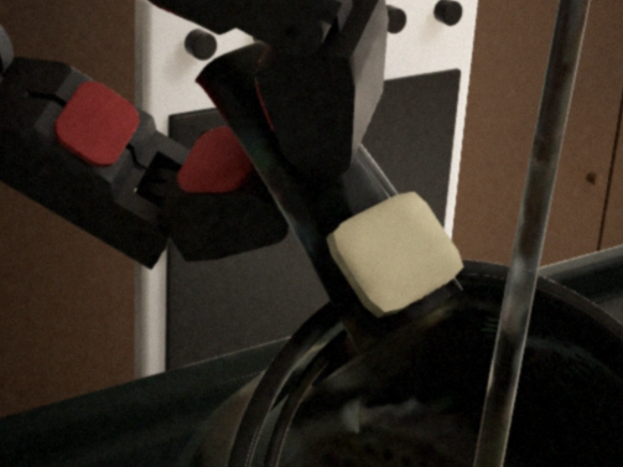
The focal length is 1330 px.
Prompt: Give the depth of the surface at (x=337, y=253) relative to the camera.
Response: Approx. 44.6 cm

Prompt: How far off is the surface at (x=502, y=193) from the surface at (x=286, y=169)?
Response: Approx. 183.9 cm

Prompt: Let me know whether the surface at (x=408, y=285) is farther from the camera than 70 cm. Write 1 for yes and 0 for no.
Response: 0

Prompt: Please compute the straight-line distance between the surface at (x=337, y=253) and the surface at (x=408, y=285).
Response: Approx. 2.7 cm

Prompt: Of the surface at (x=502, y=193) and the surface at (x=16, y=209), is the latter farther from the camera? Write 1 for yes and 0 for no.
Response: 0

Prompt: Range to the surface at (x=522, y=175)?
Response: Approx. 227.6 cm

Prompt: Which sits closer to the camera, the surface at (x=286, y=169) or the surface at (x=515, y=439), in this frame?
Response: The surface at (x=286, y=169)

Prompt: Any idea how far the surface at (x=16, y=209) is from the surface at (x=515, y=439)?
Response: Approx. 113.7 cm

